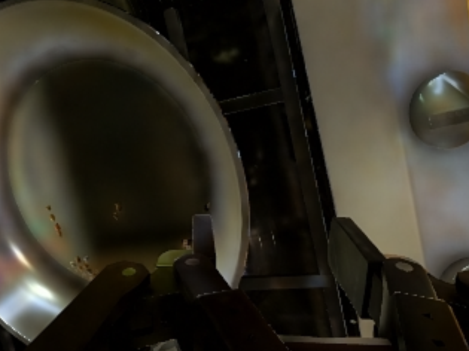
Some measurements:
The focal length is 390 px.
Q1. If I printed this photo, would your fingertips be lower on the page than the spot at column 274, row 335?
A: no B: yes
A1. A

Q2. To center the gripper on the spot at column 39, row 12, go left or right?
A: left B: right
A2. A

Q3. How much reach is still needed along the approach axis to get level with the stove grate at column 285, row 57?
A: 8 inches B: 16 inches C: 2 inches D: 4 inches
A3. D

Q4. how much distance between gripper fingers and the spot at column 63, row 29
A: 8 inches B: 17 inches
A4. A

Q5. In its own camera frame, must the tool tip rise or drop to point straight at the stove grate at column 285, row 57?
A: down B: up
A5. B

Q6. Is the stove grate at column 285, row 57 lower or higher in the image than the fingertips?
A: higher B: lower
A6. A

